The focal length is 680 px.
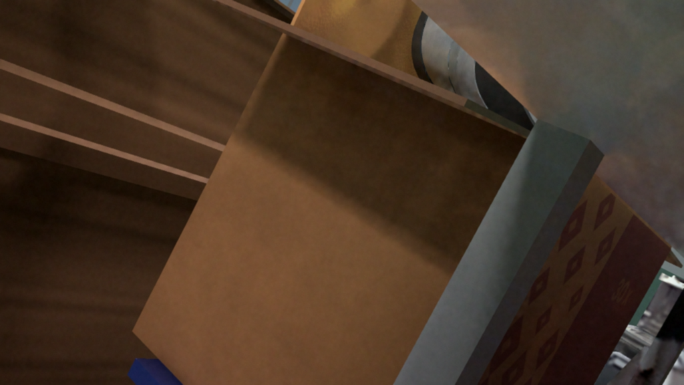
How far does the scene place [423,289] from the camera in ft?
1.344

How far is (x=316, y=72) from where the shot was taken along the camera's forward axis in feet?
1.624

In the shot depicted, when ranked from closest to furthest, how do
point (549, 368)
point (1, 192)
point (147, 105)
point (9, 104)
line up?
point (549, 368) → point (9, 104) → point (1, 192) → point (147, 105)

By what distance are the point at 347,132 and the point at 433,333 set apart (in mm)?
191

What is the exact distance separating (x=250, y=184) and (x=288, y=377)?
144 millimetres

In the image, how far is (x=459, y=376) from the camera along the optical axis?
0.303 metres

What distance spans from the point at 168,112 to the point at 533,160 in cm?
81.0

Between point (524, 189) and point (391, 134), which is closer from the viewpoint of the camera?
point (524, 189)

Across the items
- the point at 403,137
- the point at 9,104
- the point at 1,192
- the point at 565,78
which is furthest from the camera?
the point at 1,192

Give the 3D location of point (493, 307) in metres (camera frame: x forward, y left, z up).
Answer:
(0.301, -0.067, -0.051)

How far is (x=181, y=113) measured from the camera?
104.7 cm

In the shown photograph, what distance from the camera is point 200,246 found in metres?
0.521

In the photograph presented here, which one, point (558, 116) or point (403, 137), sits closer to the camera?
point (558, 116)

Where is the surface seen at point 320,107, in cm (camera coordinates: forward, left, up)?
(48.6, 1.5, 6.0)

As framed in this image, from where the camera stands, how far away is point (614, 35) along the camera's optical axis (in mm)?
152

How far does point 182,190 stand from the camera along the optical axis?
3.560 ft

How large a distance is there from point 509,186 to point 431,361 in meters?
0.087

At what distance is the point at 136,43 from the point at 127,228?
306mm

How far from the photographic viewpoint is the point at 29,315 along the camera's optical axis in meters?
1.017

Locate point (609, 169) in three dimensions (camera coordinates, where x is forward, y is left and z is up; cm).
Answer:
(35.0, -13.7, 1.2)

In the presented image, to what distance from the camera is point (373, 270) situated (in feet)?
1.416

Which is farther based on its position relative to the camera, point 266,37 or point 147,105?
point 266,37

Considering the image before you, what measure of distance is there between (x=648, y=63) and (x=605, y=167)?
20.2 cm
